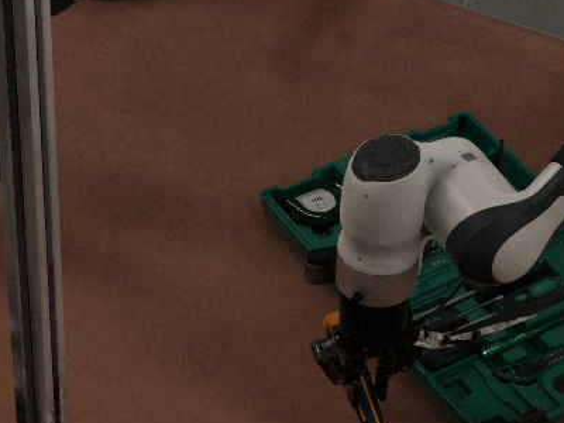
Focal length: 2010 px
Prompt: What's the z-distance of the point at x=347, y=92 from the camera in metres? Just the number.
Response: 2.88

Prompt: Give the depth of the point at x=81, y=147 relative to the camera. (in metres) Just the number.
Response: 2.77

Prompt: What depth does the camera see the point at x=288, y=315 at in metres? Just the number.
Response: 2.54

Prompt: Does the camera see the point at x=230, y=68 from a shorter distance than the point at x=136, y=348? Answer yes or no.
Response: No.

Prompt: The point at x=260, y=250 — depth in metres? Just the number.
Response: 2.63

Prompt: In the actual world, the point at x=136, y=348 is how far from the point at x=347, y=92 in metres? Just the number.
Response: 0.58

Prompt: Need depth of the point at x=100, y=279 from the camera. (in metres) Just the number.
Response: 2.58

